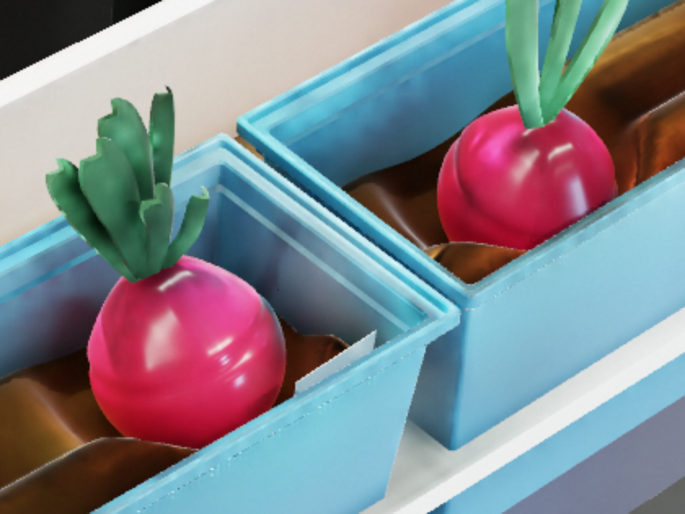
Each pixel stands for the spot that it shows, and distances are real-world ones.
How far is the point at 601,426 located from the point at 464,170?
0.344 feet

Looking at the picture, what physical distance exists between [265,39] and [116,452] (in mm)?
480

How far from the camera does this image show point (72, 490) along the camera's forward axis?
1.02 metres

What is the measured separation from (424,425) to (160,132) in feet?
0.46

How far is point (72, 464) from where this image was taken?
1027 millimetres

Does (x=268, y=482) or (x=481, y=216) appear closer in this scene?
(x=268, y=482)

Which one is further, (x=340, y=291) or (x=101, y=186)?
(x=340, y=291)

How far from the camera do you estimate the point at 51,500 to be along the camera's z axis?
1016 millimetres

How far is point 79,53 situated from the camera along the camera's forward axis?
1.42 metres

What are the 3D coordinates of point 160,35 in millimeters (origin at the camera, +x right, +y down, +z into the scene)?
(-68, -83, 1442)

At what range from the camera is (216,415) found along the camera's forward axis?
1.05 m

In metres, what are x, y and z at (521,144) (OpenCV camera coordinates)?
(0.051, -0.032, 1.114)

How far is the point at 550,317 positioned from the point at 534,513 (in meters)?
0.15

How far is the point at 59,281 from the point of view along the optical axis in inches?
42.33

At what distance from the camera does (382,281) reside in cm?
106.9

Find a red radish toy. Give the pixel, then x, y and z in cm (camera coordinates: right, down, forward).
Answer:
(485,180), at (4.1, -2.2, 111.8)

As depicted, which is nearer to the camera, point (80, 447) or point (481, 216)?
point (80, 447)

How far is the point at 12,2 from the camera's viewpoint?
2209 millimetres
